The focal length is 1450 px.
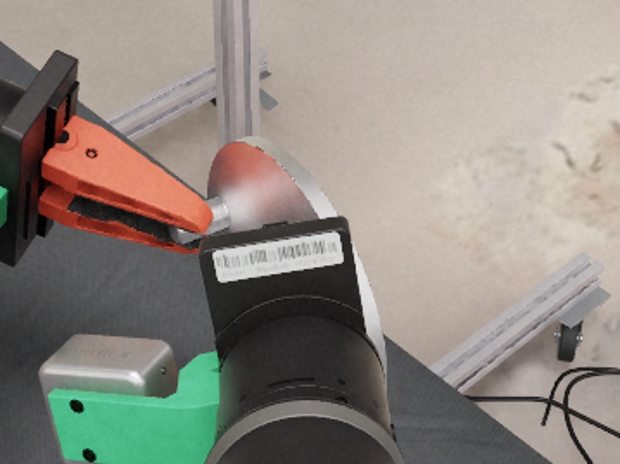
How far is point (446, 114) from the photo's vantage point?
247.1 cm

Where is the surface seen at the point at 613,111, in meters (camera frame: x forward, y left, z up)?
(2.484, -0.528, 0.209)

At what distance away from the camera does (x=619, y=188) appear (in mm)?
2332

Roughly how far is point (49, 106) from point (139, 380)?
173 mm

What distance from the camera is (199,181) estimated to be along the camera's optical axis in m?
2.335

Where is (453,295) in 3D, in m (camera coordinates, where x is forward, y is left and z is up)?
(2.150, -0.213, -0.095)

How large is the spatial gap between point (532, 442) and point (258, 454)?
1.583 meters

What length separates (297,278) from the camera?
48.5 cm

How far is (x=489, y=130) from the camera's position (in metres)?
2.441

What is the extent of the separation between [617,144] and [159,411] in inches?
80.02

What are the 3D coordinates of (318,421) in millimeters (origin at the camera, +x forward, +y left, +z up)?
(421, -3, -55)

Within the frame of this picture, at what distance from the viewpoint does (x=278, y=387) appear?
17.50 inches

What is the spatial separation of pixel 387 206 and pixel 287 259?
71.65 inches

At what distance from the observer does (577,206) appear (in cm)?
230.0

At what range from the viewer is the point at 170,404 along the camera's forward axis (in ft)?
1.560

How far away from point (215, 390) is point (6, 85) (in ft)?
0.759

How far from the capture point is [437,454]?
0.766m
